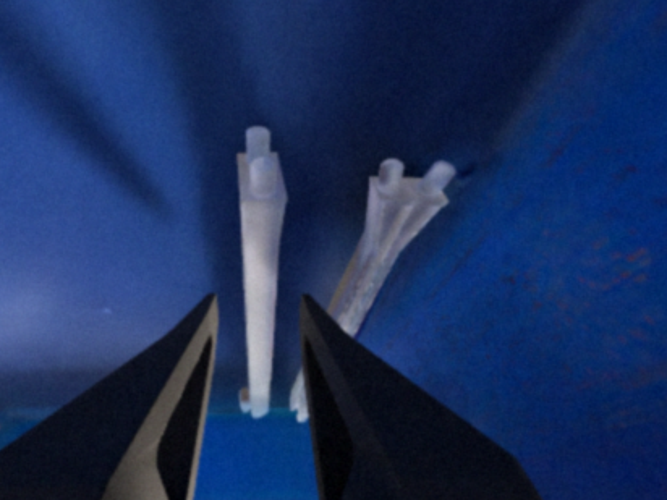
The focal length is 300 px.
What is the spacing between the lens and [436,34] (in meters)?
0.07

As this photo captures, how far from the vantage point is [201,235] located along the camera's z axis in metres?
0.10

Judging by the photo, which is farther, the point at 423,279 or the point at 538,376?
the point at 423,279

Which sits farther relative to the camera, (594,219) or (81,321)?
(81,321)

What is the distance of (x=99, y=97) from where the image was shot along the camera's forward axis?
0.196 ft

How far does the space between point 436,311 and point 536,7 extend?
3.59 inches

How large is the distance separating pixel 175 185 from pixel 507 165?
0.309 feet

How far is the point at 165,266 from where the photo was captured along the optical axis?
10.8 cm

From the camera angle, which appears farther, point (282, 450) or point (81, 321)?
point (282, 450)

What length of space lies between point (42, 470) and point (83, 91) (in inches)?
2.94

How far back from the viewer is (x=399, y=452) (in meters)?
0.05

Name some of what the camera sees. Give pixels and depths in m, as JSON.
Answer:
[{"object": "translucent white rod", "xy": [264, 198], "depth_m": 0.069}, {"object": "translucent plastic rod", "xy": [407, 212], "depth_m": 0.096}]

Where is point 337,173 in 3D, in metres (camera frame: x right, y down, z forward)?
(-0.001, -0.024, 0.094)

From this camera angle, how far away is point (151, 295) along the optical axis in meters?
0.12

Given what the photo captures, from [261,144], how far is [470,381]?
0.331 feet

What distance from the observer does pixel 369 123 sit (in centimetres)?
8.4

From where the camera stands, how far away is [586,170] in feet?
0.26

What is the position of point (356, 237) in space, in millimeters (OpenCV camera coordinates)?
(5, -6, 118)
